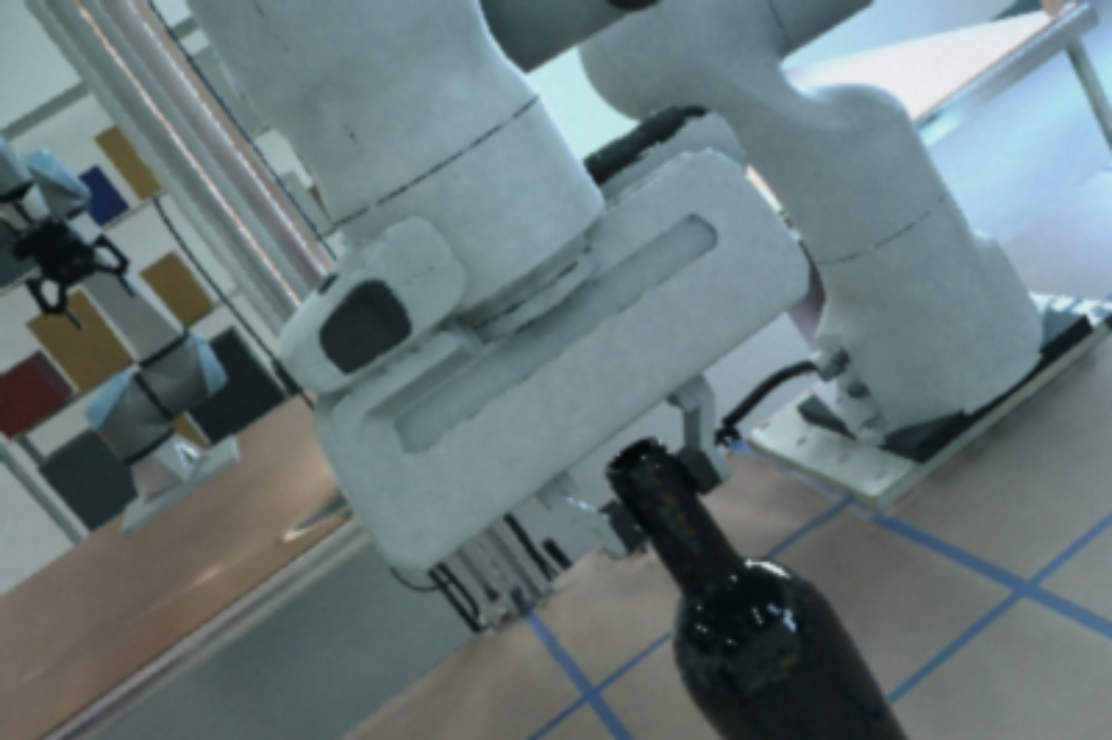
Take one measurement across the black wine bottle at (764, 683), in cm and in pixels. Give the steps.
Real size ≈ 7.1 cm
Opposite edges: (703, 720), (850, 634)
Size in pixels = √((850 - 703)² + (720 - 634)²) = 170 px
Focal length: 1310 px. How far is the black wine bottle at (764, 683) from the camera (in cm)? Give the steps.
Distance from the camera = focal length × real size / size in pixels = 1310 × 7.1 / 170 = 54.7 cm
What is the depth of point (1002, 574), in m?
0.804
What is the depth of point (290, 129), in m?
0.441
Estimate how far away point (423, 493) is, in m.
0.475
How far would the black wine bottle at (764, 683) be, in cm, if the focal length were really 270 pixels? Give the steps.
Distance from the camera = focal length × real size / size in pixels = 270 × 7.1 / 170 = 11.3 cm
